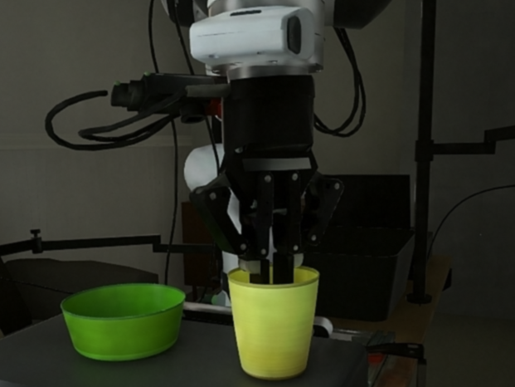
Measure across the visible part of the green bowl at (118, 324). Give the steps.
Actual size: about 10.4 cm
Opposite edges: (67, 326), (181, 318)
Size in the image = sqrt((181 - 67)^2 + (326 - 318)^2) = 114 px
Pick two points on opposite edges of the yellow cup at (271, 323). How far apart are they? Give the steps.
Actual size: about 6.5 cm
Opposite edges: (233, 324), (313, 322)
Size in the image = sqrt((313 - 233)^2 + (324 - 322)^2) = 80 px
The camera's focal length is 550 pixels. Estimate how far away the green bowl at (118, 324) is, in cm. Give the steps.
Depth = focal length * actual size / size in the image = 550 * 10.4 / 114 = 50.2 cm
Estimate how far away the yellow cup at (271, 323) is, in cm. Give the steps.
Depth = focal length * actual size / size in the image = 550 * 6.5 / 80 = 44.7 cm
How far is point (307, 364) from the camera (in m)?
0.482
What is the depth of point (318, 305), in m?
1.375
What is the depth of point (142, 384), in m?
0.450
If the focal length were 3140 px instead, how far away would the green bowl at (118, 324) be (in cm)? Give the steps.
Depth = focal length * actual size / size in the image = 3140 * 10.4 / 114 = 286.5 cm
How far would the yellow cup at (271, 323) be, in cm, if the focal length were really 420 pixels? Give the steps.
Depth = focal length * actual size / size in the image = 420 * 6.5 / 80 = 34.1 cm
